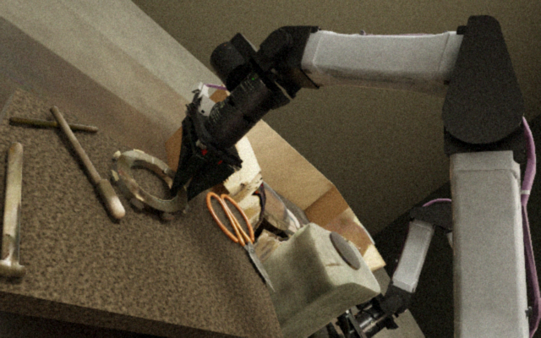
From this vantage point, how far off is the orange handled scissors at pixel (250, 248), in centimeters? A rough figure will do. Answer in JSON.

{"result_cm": 59}

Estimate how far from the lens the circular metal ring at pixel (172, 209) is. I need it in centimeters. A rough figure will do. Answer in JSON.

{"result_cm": 48}

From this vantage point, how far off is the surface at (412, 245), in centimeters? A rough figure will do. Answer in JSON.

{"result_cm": 91}

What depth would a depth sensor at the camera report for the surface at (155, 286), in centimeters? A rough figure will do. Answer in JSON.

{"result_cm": 39}

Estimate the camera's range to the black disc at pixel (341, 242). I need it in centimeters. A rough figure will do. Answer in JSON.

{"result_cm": 73}

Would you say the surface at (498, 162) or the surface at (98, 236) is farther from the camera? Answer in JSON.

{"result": "surface at (98, 236)"}

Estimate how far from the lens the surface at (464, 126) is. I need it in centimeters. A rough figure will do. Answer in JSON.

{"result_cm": 32}

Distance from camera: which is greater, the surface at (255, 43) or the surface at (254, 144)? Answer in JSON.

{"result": "surface at (255, 43)"}

